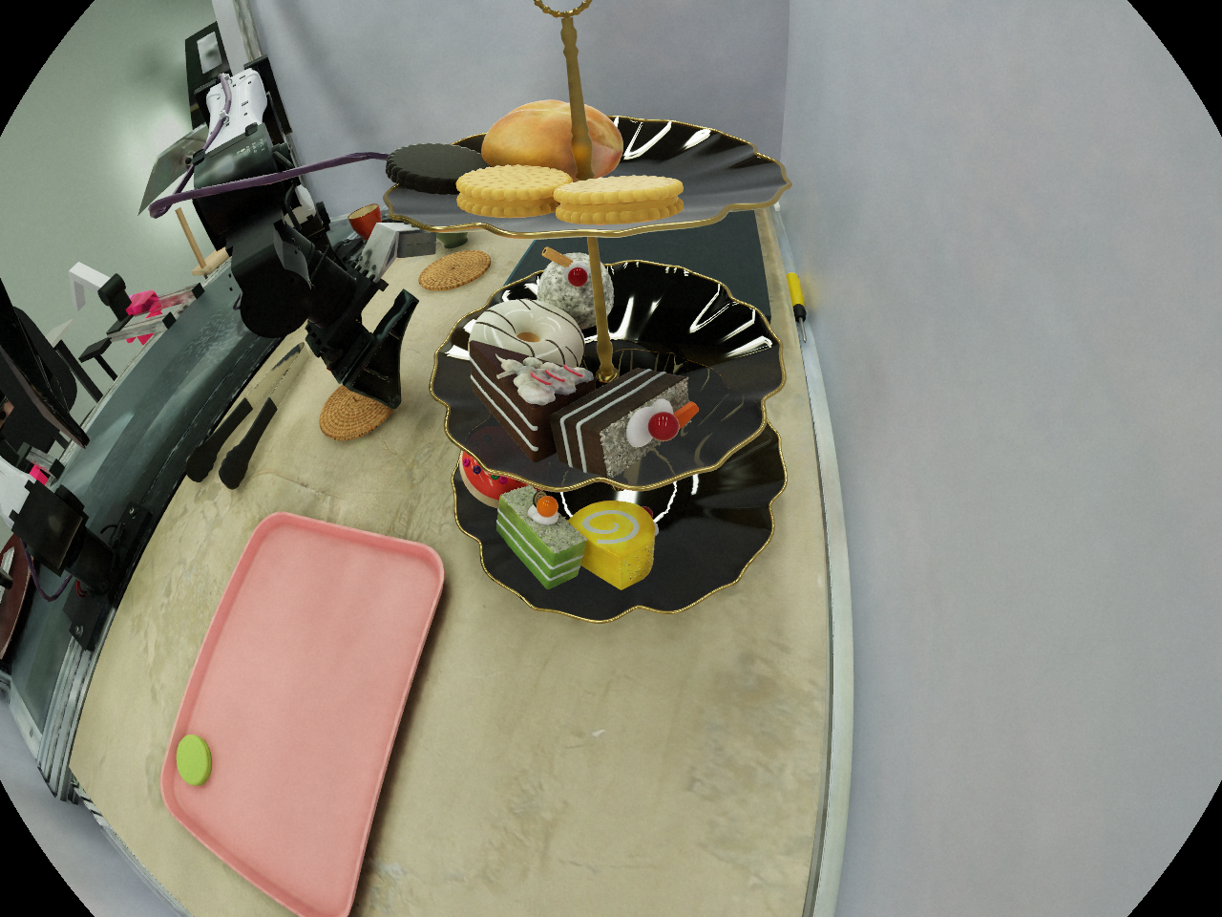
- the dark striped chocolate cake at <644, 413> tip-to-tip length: 7 centimetres
